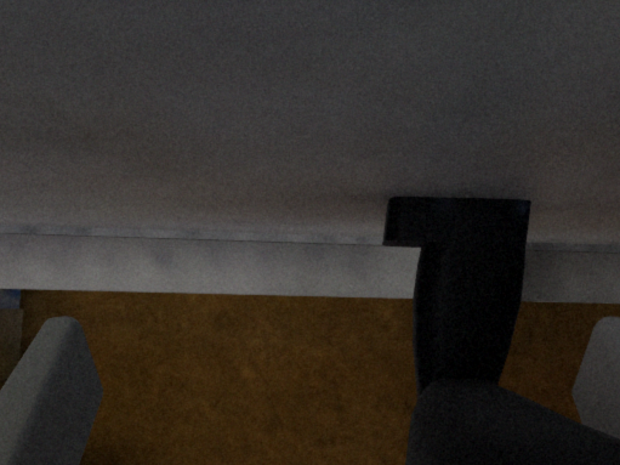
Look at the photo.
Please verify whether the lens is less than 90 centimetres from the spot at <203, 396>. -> yes
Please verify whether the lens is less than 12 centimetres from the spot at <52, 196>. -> no
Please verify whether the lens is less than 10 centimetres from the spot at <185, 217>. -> no
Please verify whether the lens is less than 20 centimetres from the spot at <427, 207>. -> yes
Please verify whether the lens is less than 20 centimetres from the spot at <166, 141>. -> yes
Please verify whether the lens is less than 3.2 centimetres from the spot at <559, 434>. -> no
